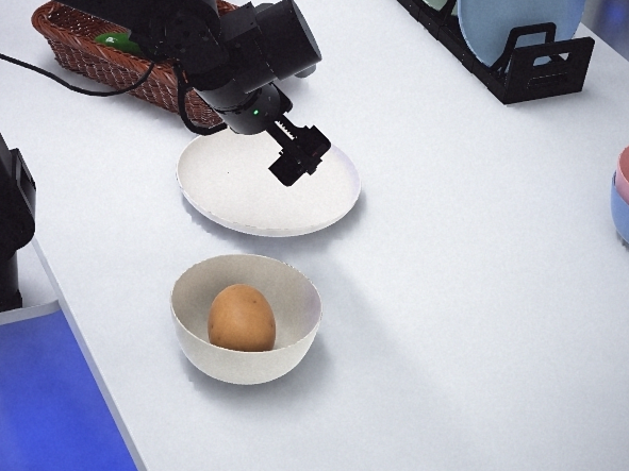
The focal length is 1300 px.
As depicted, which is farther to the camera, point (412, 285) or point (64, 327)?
point (64, 327)

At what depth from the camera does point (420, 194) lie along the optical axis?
4.836ft

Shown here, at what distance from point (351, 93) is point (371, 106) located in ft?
0.124

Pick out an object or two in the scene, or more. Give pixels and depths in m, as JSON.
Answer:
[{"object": "black dish rack", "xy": [567, 76], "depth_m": 1.669}]

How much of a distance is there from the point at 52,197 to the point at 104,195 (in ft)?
0.182

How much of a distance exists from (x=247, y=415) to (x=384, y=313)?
20.5 cm

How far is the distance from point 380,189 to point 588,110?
35.5 cm

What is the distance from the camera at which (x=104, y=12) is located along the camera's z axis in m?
1.082

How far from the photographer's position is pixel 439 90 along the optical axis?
166.2cm

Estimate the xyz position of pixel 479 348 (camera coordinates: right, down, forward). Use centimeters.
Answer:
(16.2, 11.1, 127.5)

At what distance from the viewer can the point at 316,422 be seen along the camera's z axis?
1170 mm

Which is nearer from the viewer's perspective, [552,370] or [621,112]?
[552,370]

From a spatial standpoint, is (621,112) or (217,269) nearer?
(217,269)

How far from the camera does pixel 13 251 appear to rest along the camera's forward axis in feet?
4.071

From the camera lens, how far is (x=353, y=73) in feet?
5.486

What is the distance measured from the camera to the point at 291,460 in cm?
113.0

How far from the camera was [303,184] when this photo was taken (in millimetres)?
1456

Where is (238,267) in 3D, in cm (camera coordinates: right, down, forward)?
(-7.3, 3.1, 125.6)
